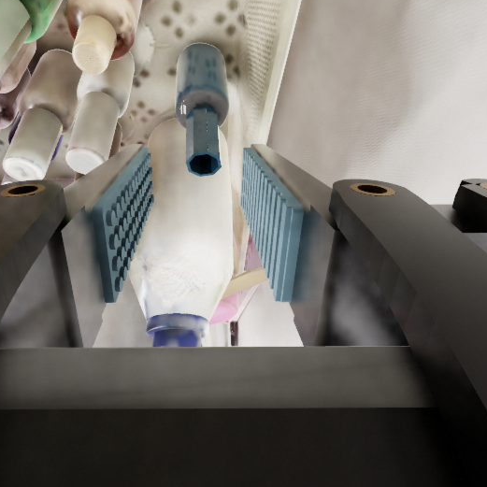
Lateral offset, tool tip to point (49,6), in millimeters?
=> Left 59 millimeters
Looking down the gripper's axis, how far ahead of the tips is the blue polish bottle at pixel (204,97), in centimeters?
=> 4.8 centimeters
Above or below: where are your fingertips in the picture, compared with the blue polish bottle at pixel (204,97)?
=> Below
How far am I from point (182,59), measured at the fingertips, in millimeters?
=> 88 millimeters
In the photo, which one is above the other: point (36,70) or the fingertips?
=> Point (36,70)
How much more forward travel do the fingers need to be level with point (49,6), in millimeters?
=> 34 millimeters
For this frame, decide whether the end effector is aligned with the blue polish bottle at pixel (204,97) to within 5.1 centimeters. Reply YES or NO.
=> YES
